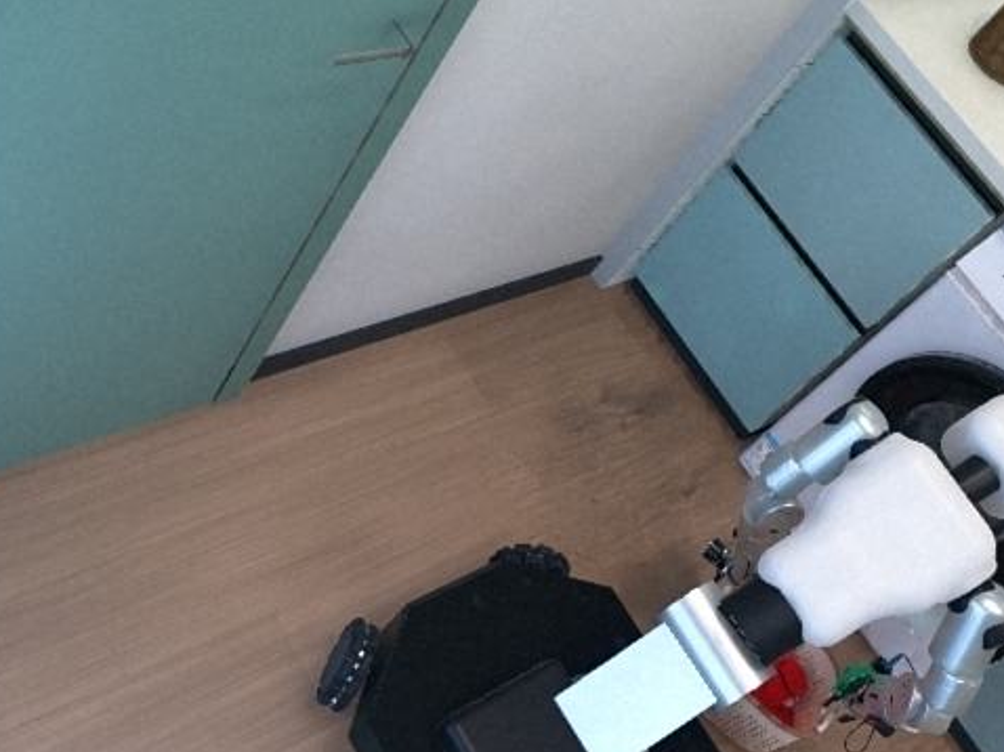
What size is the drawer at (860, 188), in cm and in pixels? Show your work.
Physical span ≈ 44.7 cm
Edges: (783, 98), (932, 272)
Span in the image = √((932 - 783)² + (272 - 98)²) = 229 px
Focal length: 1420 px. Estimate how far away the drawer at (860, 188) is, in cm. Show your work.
Depth = focal length · physical span / span in the image = 1420 · 44.7 / 229 = 277.2 cm
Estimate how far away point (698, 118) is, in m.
2.850
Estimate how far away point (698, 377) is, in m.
3.194
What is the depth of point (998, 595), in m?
2.174
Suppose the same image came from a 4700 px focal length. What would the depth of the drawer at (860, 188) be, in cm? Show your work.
Depth = focal length · physical span / span in the image = 4700 · 44.7 / 229 = 917.4 cm
